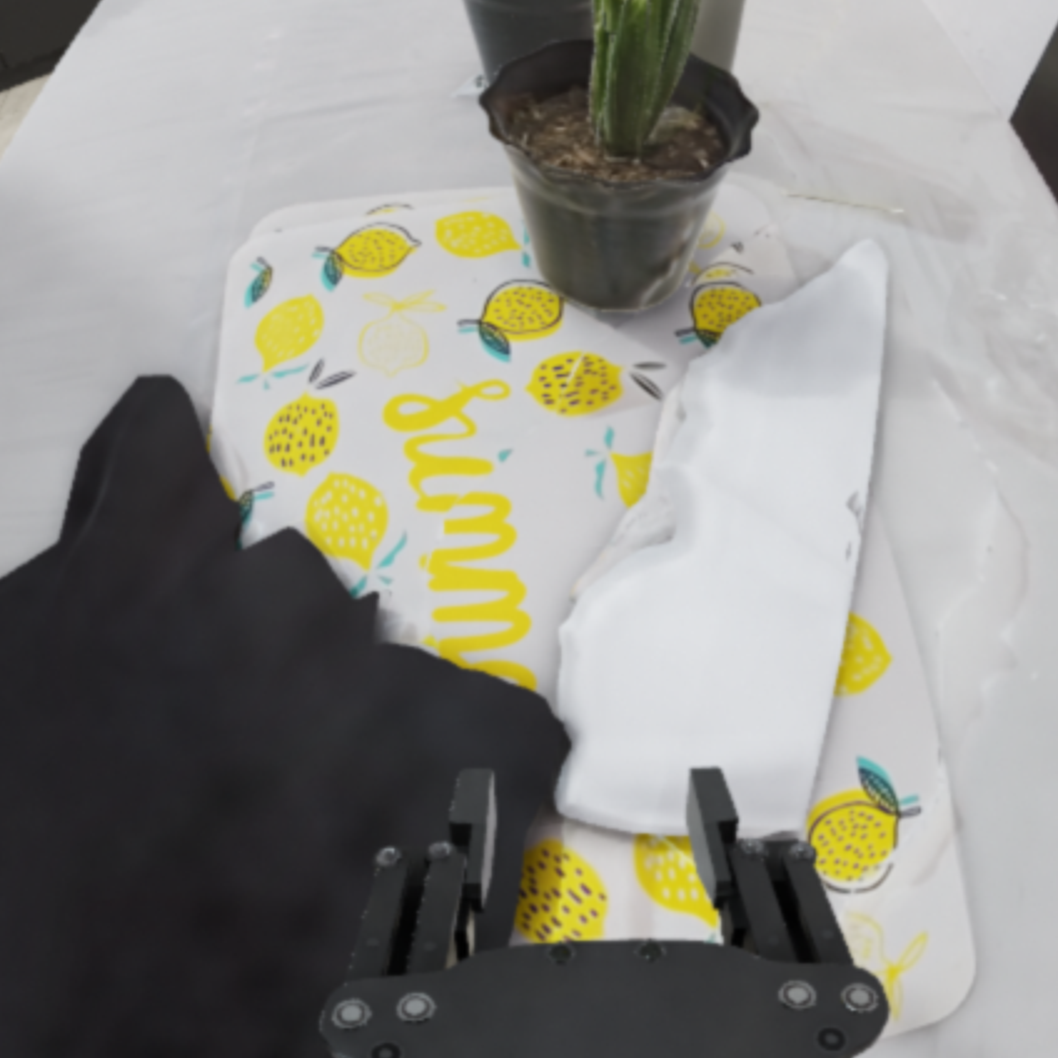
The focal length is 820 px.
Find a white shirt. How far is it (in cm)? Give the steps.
Location: (762, 542)
Endpoints: (626, 515), (858, 554)
Size in the image = sqrt((858 - 626)**2 + (554 - 515)**2) = 235 px
Actual size ~ 10.1 cm
Depth = focal length * actual size / size in the image = 820 * 10.1 / 235 = 35.2 cm
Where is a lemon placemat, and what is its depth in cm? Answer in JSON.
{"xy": [417, 198], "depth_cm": 41.6}
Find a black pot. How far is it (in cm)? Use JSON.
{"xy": [625, 71], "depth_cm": 27.4}
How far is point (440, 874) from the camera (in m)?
0.15
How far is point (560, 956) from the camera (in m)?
0.12
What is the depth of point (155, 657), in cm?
30.9
